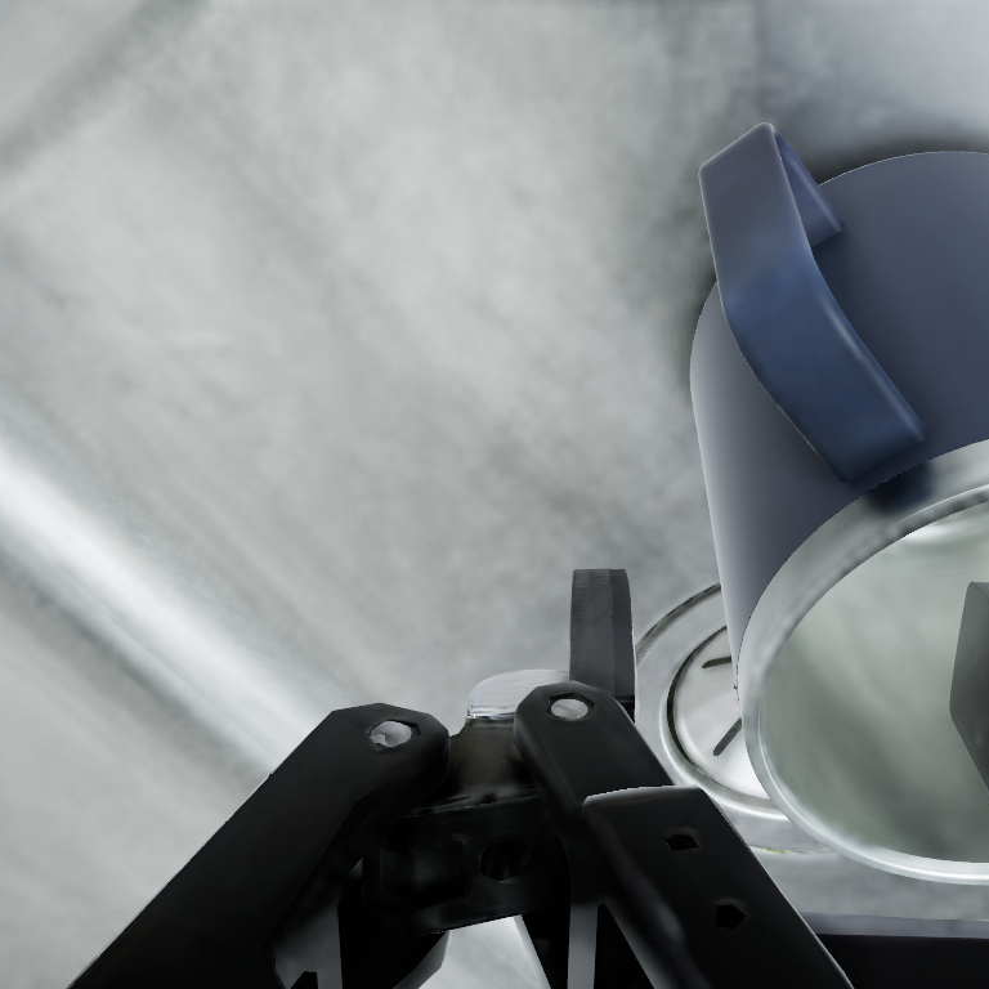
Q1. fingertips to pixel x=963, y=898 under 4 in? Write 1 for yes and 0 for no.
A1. 0

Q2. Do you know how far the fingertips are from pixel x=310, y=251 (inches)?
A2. Pixel x=310, y=251 is 5.0 in away.

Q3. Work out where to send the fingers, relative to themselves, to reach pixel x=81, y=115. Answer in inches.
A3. That's 4.9 in to the left, 2.7 in up and 3.0 in forward.

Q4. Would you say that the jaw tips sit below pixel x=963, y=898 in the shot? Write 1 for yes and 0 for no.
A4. 0.

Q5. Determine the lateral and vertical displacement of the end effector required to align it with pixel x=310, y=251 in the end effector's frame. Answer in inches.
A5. To line the gripper up with pixel x=310, y=251 in its own frame, it should move 3.3 in to the left and 1.6 in up.

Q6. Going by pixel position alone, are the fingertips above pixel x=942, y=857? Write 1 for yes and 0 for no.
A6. 1.

